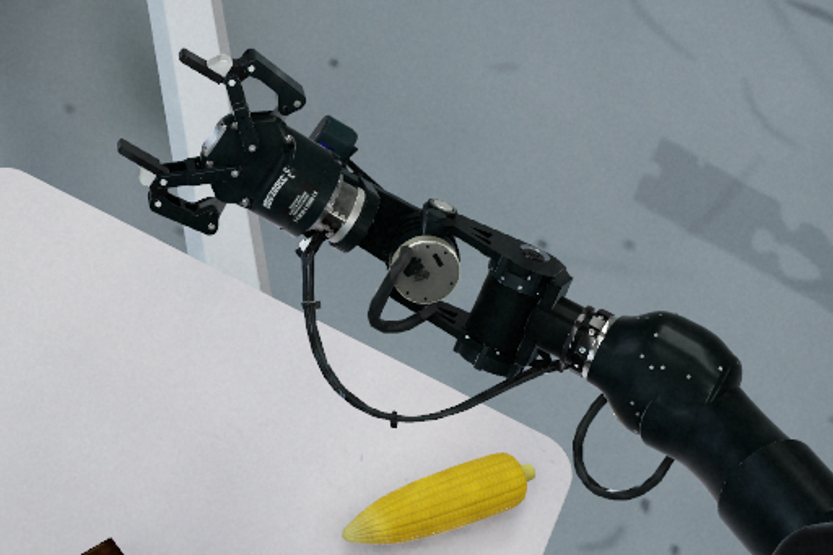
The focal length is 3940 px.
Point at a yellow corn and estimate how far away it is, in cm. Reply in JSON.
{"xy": [388, 523], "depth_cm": 337.9}
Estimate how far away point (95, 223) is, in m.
3.489
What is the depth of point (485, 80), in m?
4.687
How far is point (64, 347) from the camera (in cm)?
341.2
